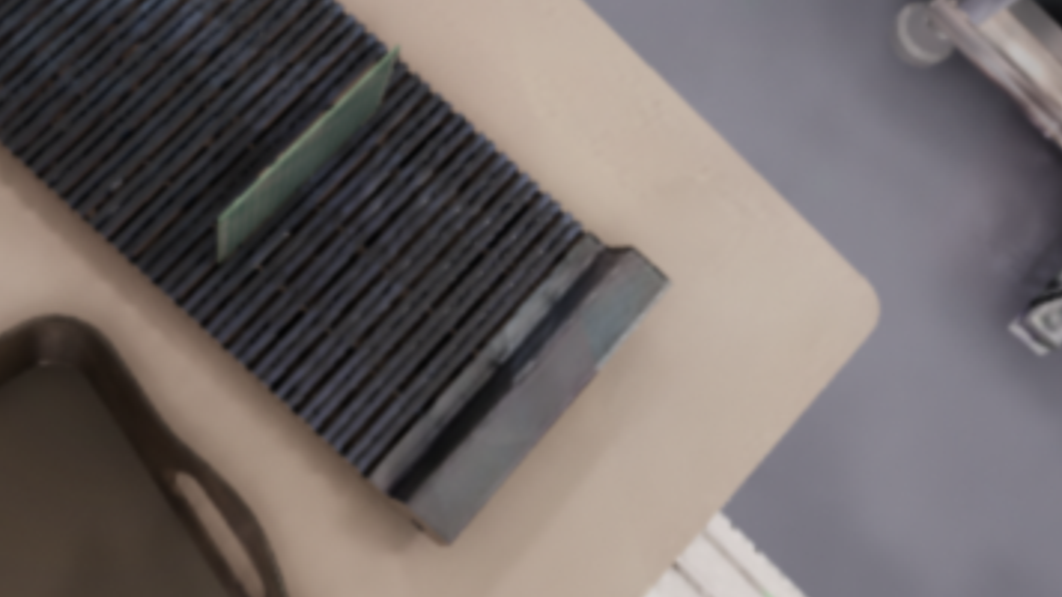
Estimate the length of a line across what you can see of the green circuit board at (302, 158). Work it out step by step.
Actual size ≈ 12.4 cm
Opposite edges: (218, 241), (393, 70)
Size in pixels = √((393 − 218)² + (241 − 70)²) = 245 px
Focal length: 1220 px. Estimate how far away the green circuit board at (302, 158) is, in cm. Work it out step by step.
Distance = focal length × actual size ÷ size in pixels = 1220 × 12.4 ÷ 245 = 61.7 cm
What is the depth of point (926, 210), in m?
1.732
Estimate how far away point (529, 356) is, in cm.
61.4
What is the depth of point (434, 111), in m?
0.656
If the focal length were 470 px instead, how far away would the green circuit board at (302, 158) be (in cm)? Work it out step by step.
Distance = focal length × actual size ÷ size in pixels = 470 × 12.4 ÷ 245 = 23.8 cm
